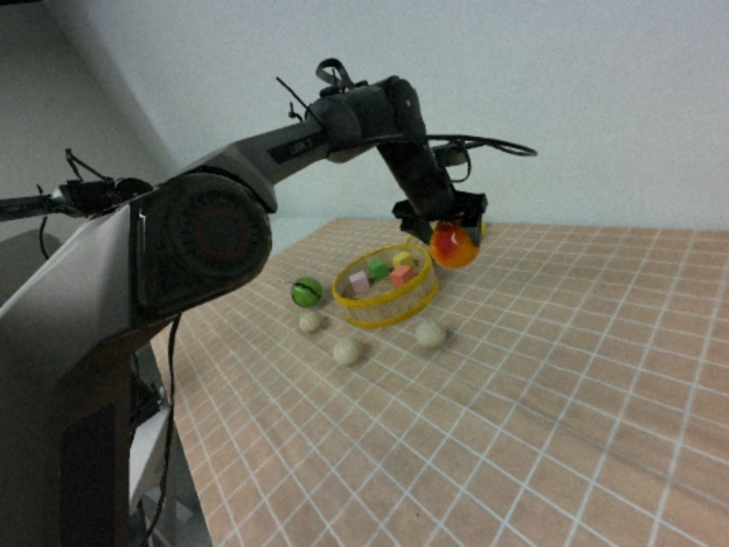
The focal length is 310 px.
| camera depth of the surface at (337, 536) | 333 millimeters. |
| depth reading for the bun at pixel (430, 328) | 492 millimeters. |
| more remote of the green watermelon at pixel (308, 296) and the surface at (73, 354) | The green watermelon at pixel (308, 296). |
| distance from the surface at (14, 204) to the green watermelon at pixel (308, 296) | 489 millimeters. |
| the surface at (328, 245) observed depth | 1130 millimeters. |
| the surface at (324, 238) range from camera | 1217 millimeters. |
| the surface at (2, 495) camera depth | 141 millimeters. |
